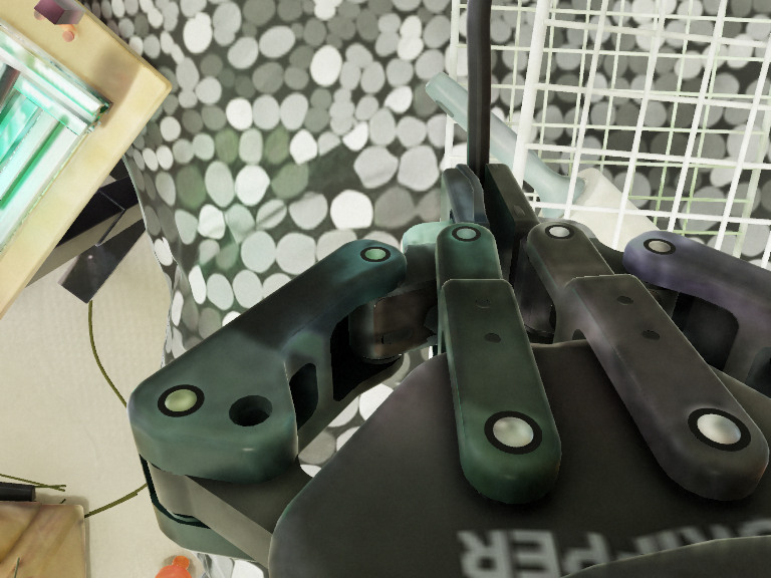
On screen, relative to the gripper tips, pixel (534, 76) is higher.
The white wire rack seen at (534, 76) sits 287 mm from the camera.
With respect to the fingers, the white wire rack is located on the right.
